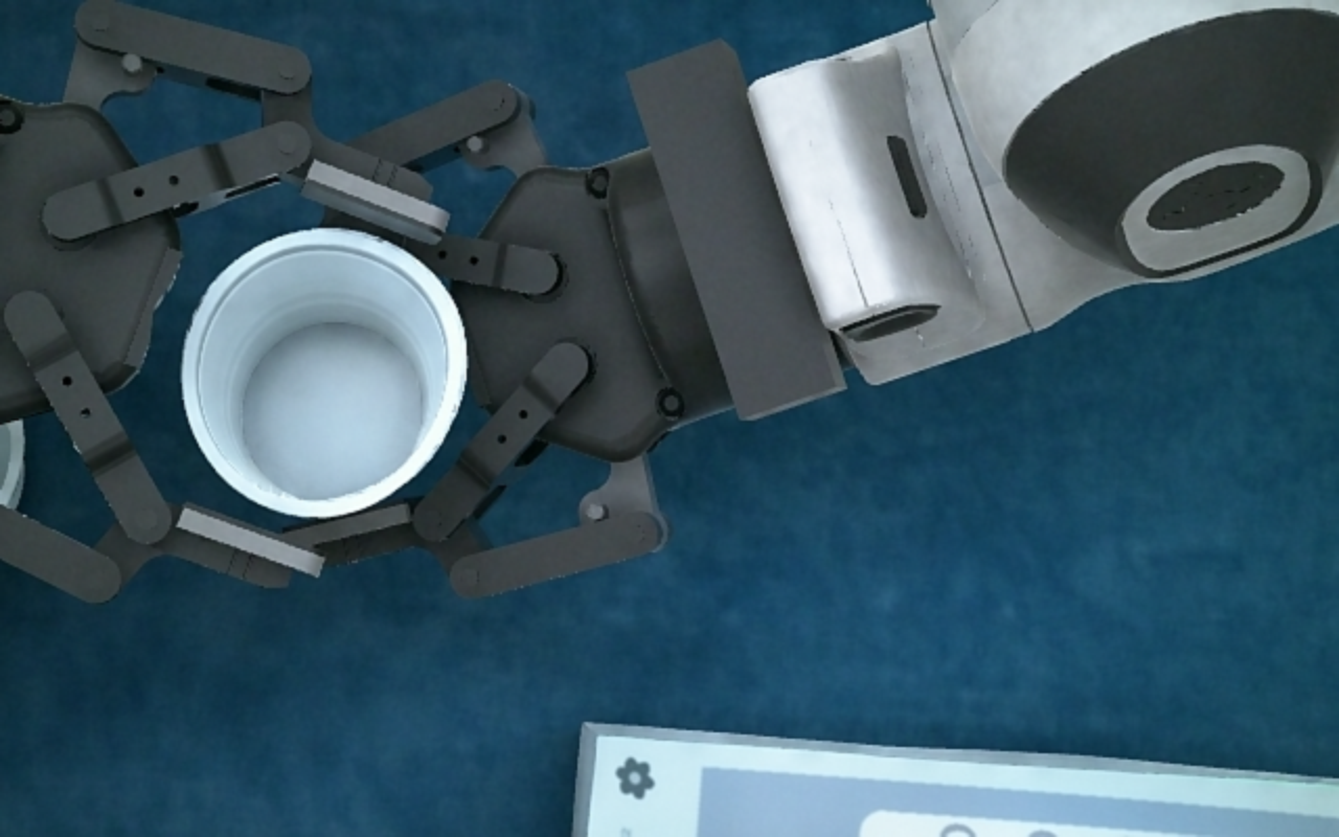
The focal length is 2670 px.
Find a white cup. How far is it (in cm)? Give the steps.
Position in the image: (304, 346)
Opposite edges: (255, 501), (383, 244)
Apparent size = √((383 - 255)² + (501 - 244)²) = 287 px
True size ≈ 7.4 cm
Distance from the camera = focal length · true size / apparent size = 2670 · 7.4 / 287 = 68.8 cm
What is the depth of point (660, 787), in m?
0.783
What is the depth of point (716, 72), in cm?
65.3
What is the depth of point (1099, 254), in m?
0.640
